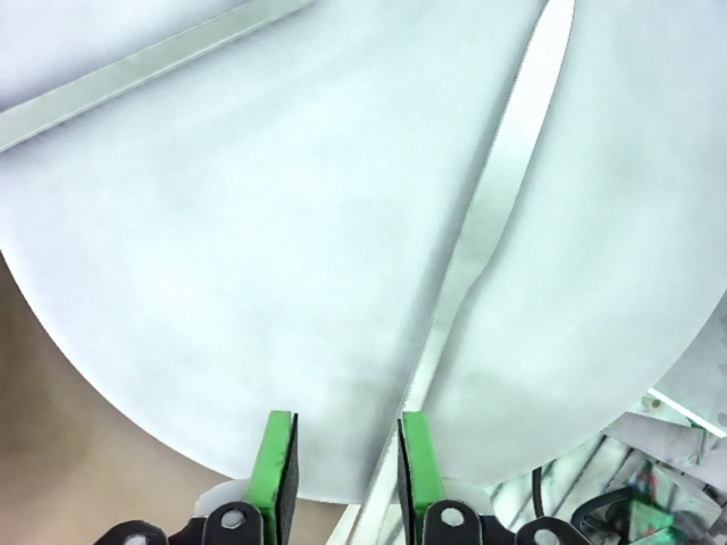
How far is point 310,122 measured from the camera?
0.166 m

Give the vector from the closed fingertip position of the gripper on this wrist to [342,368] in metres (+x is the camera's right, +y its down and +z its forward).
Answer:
(-0.003, -0.015, 0.034)

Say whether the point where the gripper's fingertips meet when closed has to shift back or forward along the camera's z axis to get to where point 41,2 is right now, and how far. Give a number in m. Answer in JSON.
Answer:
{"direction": "back", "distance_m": 0.018}

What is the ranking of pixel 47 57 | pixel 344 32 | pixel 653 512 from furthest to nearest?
pixel 653 512
pixel 344 32
pixel 47 57

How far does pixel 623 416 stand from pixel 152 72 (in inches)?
15.61

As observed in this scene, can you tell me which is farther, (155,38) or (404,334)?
(404,334)

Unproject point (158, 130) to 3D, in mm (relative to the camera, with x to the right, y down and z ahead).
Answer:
(-64, -45, 157)

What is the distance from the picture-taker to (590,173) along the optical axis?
0.187m

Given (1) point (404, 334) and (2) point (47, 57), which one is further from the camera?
(1) point (404, 334)

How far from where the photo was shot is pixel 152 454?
191 mm

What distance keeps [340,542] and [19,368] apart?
11.72 inches

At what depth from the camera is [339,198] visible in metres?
0.173

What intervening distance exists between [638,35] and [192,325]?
18.4 centimetres

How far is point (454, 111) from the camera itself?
0.567ft

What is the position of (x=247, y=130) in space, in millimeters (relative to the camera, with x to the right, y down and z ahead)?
(-38, -46, 163)

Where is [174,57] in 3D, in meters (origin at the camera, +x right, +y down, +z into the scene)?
(-0.050, -0.057, 0.134)

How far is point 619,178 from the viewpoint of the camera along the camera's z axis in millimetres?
189

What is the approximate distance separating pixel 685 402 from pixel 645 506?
0.423 feet

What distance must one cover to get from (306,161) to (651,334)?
0.147m

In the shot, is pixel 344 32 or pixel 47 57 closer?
pixel 47 57

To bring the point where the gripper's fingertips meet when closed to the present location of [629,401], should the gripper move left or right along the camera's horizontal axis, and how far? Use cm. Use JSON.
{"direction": "right", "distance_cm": 10.8}

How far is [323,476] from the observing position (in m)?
0.183

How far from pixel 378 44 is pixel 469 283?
0.279 feet

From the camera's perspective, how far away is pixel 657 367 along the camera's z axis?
0.194 m

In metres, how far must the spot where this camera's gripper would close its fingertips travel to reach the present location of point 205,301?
0.067

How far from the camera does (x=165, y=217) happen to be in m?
0.163

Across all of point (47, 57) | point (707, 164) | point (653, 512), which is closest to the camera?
point (47, 57)
